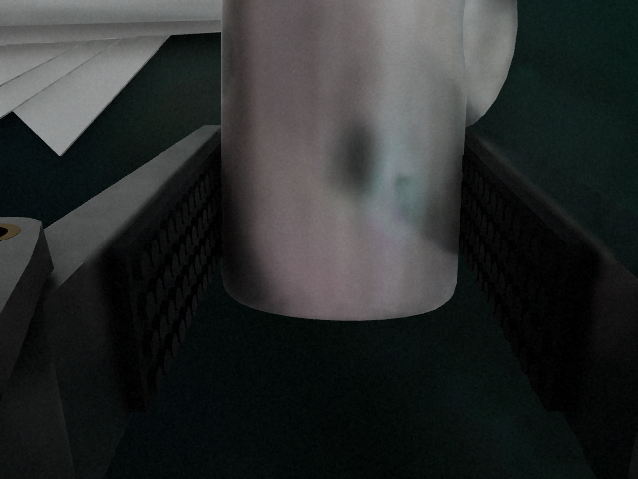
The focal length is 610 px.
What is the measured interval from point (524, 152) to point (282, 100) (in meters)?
0.040

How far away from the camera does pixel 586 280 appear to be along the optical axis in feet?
0.206

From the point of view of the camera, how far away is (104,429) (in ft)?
0.205

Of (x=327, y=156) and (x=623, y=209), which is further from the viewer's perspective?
(x=327, y=156)

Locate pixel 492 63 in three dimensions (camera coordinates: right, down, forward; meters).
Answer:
(0.030, -0.031, 0.107)

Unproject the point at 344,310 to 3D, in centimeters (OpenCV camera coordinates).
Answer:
(0.4, 1.1, 9.8)

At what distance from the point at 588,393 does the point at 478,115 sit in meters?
0.066

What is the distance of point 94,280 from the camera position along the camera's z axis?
6.0 centimetres

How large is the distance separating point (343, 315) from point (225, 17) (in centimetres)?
5.4

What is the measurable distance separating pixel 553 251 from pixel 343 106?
0.137ft

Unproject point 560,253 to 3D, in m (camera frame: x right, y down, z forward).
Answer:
(0.025, 0.002, 0.064)

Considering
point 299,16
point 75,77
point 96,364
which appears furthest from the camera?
point 75,77

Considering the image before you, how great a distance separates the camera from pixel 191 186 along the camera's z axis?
94 millimetres

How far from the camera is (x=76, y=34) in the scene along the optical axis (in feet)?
0.617

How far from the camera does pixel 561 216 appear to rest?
0.070 m

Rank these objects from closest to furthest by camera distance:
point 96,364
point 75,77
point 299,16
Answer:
point 96,364, point 299,16, point 75,77

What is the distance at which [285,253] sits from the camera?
0.099 meters

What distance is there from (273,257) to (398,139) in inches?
1.08

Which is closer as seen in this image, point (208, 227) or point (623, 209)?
point (623, 209)

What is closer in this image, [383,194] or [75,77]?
[383,194]

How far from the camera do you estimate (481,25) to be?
4.07 inches

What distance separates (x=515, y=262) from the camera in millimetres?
77

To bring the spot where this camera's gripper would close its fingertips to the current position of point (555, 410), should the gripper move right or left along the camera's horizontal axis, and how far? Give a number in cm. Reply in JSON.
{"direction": "right", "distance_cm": 2.2}

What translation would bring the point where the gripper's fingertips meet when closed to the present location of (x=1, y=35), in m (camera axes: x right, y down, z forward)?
(-0.102, -0.048, 0.054)

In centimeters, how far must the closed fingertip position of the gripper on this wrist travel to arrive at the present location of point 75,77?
11.4

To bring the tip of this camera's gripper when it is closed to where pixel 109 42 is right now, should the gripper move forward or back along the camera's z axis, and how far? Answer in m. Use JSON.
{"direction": "forward", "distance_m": 0.063}
